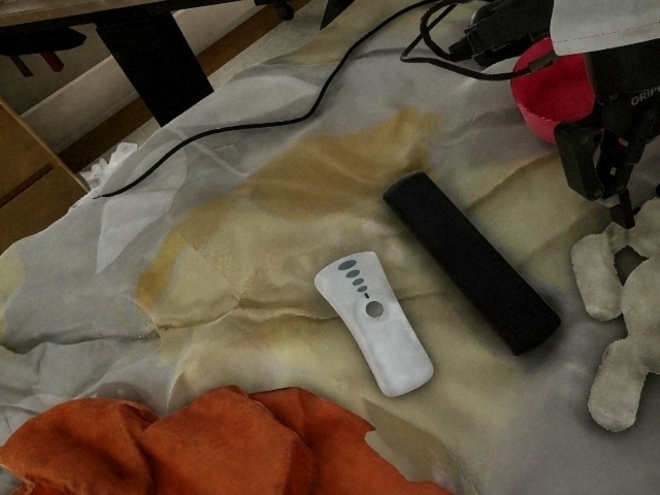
**The black bar at (451,245) is how far from the camera? Reply in plain English.**
Measured from the camera, the black bar at (451,245) is 594 mm away.

**Between pixel (614,409) and the black cable at (424,2), how far is it? Reply in plain English.**
The 3D distance between the black cable at (424,2) and pixel (614,409) comes to 550 mm.

**Has the white remote at (378,312) got more than 900 mm of space between it and the camera?**
no

**Depth to pixel (463,219), please. Reply in plain English.**
The scene depth at pixel (463,219) is 603 mm.

**The black bar at (451,245) is how far from pixel (463,219)? Reply in plain English.**
The straight-line distance between pixel (463,219) and the black bar at (451,245) is 30 mm.

**What's the depth of the black cable at (424,2) in this frame? Reply in plain English.**
The distance between the lens and the black cable at (424,2) is 813 mm.

**Tell me if pixel (411,335) is nearer to the camera than 200 mm.**
no

**Give me the depth of pixel (612,192). Reply in plain English.**
The depth of pixel (612,192) is 488 mm.

